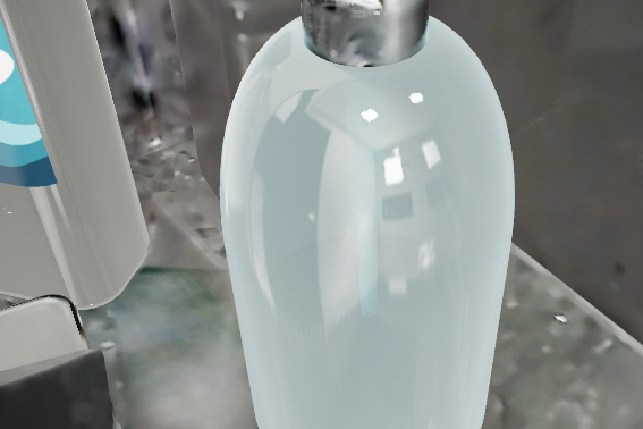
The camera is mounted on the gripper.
forward reach from the gripper tips to the spot at x=408, y=34 (inches) ... 3
sensor-to-soap dispenser bottle at x=360, y=245 distance (inches) ... 7
